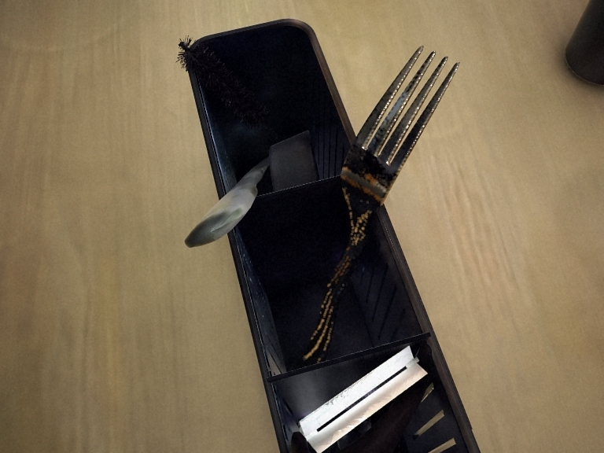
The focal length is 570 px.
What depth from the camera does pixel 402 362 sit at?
20.3 centimetres

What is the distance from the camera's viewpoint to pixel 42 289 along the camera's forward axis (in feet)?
1.104

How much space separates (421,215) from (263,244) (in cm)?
12.3

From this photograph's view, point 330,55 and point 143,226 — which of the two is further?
point 330,55

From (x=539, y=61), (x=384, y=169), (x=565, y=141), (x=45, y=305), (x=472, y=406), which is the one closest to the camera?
(x=384, y=169)

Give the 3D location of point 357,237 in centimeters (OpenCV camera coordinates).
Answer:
(2.3, 0.4, 24.1)

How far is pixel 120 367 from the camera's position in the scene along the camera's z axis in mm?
314

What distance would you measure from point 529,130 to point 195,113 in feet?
0.729

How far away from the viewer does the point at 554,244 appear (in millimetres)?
338

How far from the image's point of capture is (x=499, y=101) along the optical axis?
0.386 metres

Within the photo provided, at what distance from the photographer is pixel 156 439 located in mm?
297

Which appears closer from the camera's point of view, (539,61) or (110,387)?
(110,387)

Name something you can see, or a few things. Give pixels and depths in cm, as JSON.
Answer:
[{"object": "straw brush", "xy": [202, 70], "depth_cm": 26.9}, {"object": "metal utensil", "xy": [237, 196], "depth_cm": 18.1}, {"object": "dark utensil", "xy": [363, 163], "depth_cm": 22.3}]

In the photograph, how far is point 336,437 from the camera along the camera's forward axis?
0.599 feet

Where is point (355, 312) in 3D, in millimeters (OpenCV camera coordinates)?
(30, 48, 320)

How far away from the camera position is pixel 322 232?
27.2cm

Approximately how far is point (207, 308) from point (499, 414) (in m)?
0.166

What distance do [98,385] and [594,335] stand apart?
0.270 metres
